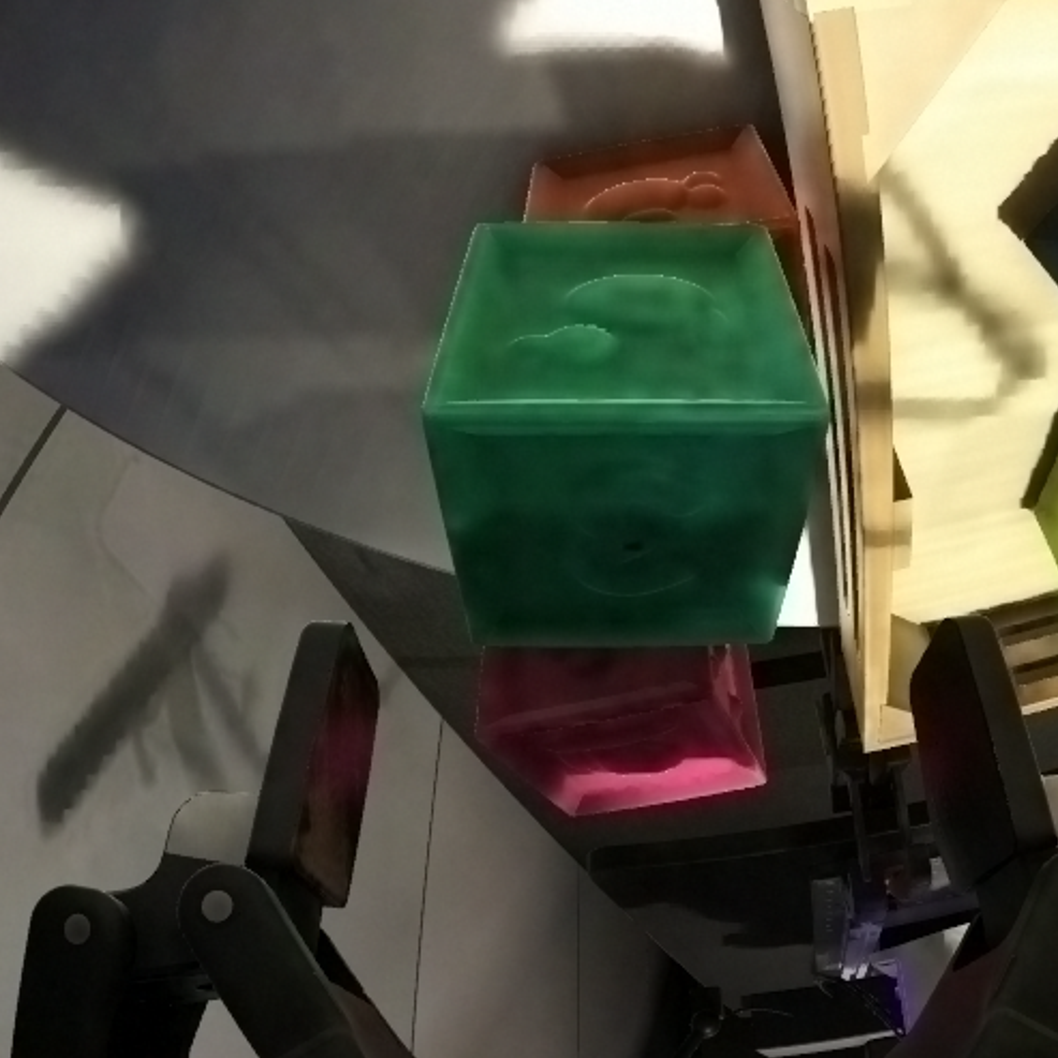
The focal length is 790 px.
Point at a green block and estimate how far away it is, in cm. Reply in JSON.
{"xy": [651, 421], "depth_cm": 10.0}
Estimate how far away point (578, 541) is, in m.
0.12
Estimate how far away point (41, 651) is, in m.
0.74
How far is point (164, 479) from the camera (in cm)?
104.1
